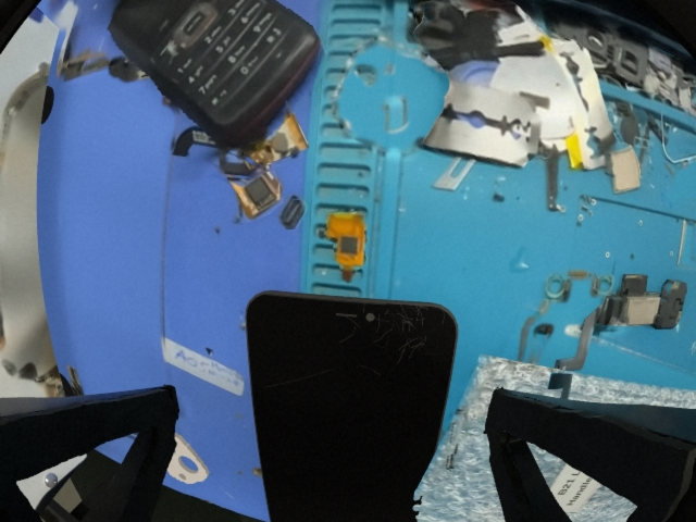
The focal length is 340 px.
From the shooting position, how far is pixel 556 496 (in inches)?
4.25

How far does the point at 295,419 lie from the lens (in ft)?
0.386

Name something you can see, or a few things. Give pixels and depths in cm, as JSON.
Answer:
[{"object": "black phone screen", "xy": [345, 437], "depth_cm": 11.6}, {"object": "flex cable scrap", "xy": [250, 190], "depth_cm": 10.9}, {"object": "black keypad phone", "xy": [239, 104], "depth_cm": 9.3}, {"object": "orange flex circuit", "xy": [352, 244], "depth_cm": 10.4}]

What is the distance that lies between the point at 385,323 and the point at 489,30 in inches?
3.87

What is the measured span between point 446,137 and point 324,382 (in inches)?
3.50

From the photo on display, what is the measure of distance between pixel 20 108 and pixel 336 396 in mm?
182

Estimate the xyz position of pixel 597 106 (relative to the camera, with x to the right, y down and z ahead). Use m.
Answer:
(0.083, -0.051, 0.083)

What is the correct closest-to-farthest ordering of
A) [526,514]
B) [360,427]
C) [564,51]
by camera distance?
[526,514] < [564,51] < [360,427]

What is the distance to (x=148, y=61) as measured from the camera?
0.309 ft

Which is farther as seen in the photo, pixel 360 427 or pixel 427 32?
pixel 360 427

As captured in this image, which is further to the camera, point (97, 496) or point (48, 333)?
point (97, 496)

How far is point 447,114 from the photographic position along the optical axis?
0.091 meters

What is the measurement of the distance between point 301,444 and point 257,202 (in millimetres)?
93

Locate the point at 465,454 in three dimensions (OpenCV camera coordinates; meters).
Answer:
(0.044, 0.072, 0.108)

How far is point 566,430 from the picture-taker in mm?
47

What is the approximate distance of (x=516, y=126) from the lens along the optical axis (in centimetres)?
8.8

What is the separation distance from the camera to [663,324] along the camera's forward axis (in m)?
0.089

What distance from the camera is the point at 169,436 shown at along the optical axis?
7.7 centimetres
